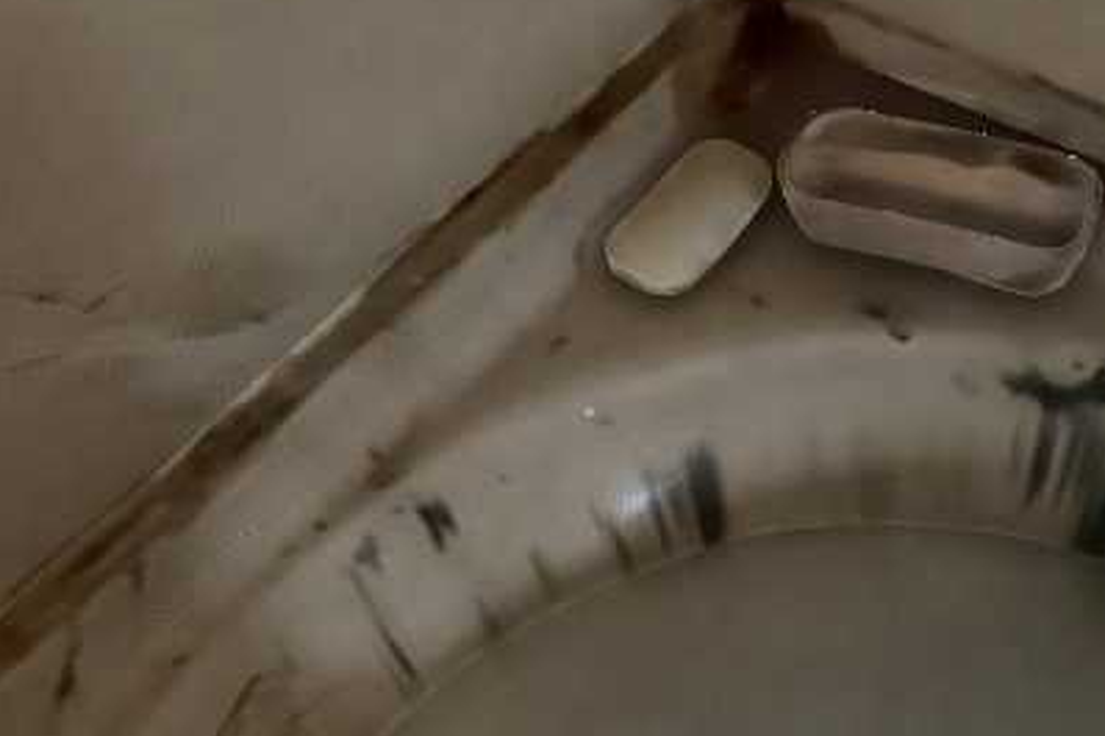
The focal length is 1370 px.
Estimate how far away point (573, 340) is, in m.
0.444
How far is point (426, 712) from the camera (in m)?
0.443
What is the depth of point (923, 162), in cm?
44.8
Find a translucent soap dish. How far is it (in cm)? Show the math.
Location: (828, 190)
Edges: (780, 158), (1091, 235)
Apparent span = √((1091 − 780)² + (235 − 158)²) = 320 px
Physical span ≈ 9.9 cm
Depth = focal length × physical span / apparent span = 1370 × 9.9 / 320 = 42.4 cm
